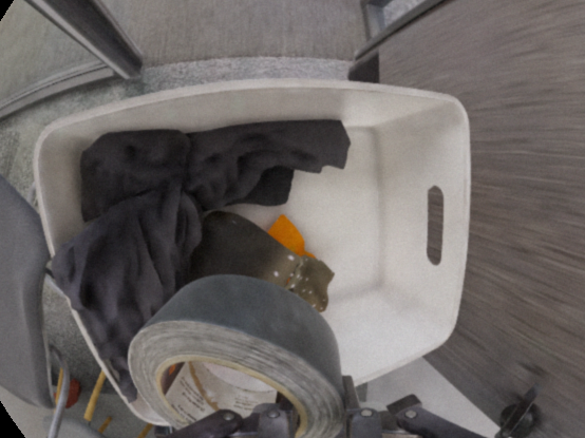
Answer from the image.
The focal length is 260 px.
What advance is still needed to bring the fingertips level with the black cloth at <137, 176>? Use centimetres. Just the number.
4.2
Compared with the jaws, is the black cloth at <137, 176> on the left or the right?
left
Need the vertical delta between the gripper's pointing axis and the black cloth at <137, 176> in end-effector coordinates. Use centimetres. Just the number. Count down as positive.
-14.3
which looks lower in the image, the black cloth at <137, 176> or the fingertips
the fingertips
